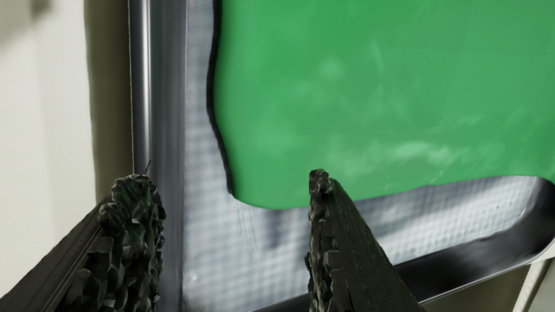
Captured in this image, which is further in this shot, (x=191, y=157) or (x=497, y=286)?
(x=497, y=286)

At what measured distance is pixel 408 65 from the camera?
19.7 centimetres

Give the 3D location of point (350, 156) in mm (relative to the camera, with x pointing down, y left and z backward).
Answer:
(0, -28, -200)

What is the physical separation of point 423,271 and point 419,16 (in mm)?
133

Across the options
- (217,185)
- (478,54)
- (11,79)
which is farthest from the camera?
(478,54)

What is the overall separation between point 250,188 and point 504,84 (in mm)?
128

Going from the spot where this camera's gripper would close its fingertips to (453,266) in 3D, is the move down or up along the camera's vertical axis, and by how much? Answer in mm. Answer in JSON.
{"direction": "down", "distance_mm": 50}

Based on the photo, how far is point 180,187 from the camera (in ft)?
0.58

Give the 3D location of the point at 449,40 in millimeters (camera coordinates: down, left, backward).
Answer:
(-45, -66, -202)

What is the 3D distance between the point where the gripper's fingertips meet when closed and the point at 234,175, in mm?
87

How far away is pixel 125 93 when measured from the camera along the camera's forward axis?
0.16m

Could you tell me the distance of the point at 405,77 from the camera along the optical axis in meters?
0.20

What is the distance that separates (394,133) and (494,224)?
12.2 cm

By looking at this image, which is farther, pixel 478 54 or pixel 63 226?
pixel 478 54

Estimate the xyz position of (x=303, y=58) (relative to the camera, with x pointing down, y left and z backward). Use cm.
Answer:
(-3.3, -0.9, -17.4)

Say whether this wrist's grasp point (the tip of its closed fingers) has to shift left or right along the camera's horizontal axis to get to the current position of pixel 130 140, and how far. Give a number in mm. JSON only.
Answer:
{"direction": "left", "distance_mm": 39}

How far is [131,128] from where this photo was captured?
0.540 feet

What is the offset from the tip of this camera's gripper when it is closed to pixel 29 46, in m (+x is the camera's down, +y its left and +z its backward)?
(-0.037, 0.059, -0.047)

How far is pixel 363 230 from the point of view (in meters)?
0.07

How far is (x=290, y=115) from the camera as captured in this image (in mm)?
178

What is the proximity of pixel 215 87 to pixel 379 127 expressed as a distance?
0.234 ft

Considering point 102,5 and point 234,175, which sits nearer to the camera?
point 102,5

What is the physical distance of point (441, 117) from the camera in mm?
218

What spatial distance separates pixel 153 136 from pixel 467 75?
135 millimetres

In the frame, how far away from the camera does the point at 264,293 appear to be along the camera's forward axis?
0.22m

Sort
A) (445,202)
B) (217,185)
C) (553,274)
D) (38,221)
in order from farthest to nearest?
(553,274) > (445,202) > (217,185) > (38,221)

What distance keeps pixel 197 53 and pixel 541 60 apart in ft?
0.54
